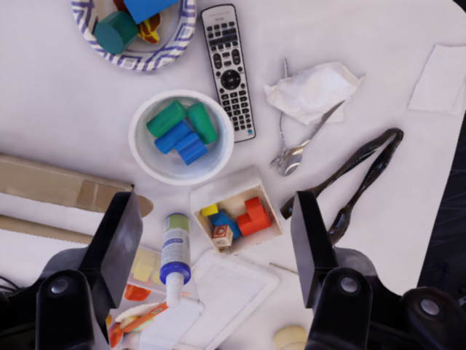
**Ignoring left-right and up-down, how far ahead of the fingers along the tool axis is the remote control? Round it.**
about 0.36 m

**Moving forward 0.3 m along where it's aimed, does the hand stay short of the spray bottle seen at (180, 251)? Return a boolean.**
false

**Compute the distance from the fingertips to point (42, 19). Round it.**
about 0.44 m

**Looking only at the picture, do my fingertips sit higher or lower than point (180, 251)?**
higher

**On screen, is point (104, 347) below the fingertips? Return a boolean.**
true

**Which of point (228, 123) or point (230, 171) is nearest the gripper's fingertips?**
point (228, 123)

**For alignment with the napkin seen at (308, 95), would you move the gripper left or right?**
right

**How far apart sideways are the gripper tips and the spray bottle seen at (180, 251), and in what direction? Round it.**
left by 0.08 m

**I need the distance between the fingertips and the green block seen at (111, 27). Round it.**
about 0.34 m

